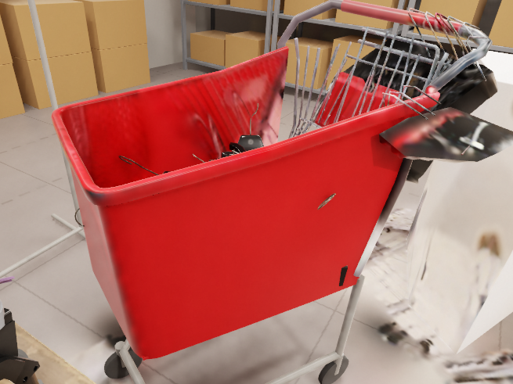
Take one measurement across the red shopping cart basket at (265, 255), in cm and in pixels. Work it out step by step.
Physical span: about 88.7 cm
Edge pixels: (99, 284), (497, 125)
Span in pixels = sqrt((497 - 99)^2 + (284 - 125)^2) = 429 px
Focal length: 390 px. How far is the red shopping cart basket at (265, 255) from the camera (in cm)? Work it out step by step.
Distance = focal length * physical span / span in pixels = 390 * 88.7 / 429 = 80.6 cm
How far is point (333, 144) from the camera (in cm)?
75.1
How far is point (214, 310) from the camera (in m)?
0.819
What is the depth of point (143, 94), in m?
0.920
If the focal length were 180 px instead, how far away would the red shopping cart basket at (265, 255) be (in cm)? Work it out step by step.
Distance = focal length * physical span / span in pixels = 180 * 88.7 / 429 = 37.2 cm
